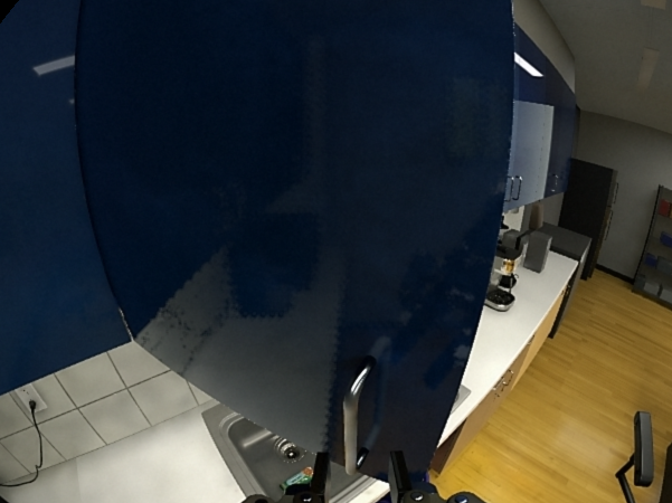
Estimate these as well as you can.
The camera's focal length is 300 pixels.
Input: Please report the distance between the lens and the point at (x=253, y=245). Measure in cm. No need to be exact.
Output: 17 cm.
Input: Need the left-right offset of the point at (x=181, y=347) wrt the fingertips. Measure in cm. No need to be exact.
Output: Left: 19 cm.
Input: Is the point at (x=394, y=337) less than 4 cm from where the fingers end? (yes/no)
Output: No.
Input: Estimate the vertical offset, in the gripper's frame, from the end-effector axis to the point at (x=181, y=347). Measure in cm. No need to be exact.
Output: Up: 3 cm.
Input: In the wrist cam view, is the point at (x=253, y=245) up or down from where the gripper points, and by how much, in cm? No need to be exact.
Output: Up: 12 cm.
Input: Say whether the arm needs to shift left or right to align with the point at (x=253, y=245).
Output: Left.
Input: How much farther forward along the gripper's axis is the point at (x=181, y=347) than the fingertips, in cm? No need to be exact.
Output: 14 cm.
